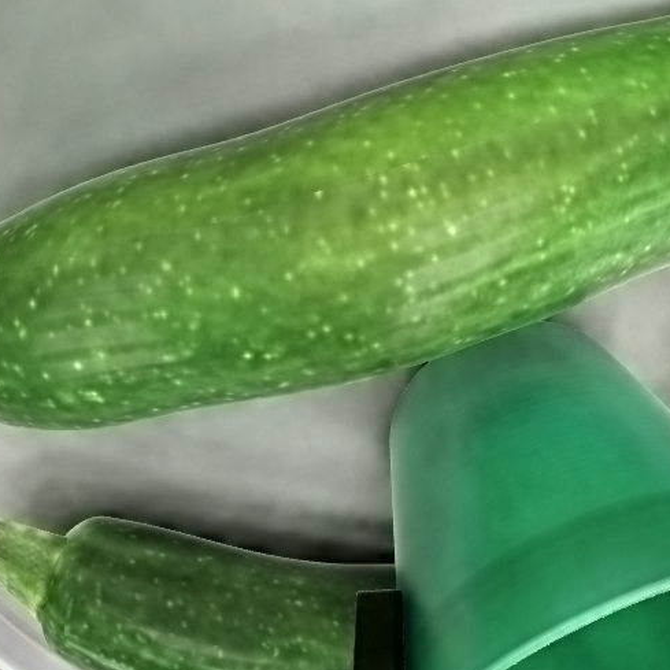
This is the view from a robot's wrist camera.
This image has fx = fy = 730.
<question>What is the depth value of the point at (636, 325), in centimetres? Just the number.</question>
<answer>16.0</answer>
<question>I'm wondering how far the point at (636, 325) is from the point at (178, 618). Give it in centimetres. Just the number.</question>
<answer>12.3</answer>
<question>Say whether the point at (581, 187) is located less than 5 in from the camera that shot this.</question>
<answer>Yes.</answer>
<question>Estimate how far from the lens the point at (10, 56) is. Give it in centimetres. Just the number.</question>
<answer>12.3</answer>
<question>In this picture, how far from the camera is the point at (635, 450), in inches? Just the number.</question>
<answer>4.1</answer>
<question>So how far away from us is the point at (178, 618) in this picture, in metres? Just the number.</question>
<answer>0.151</answer>
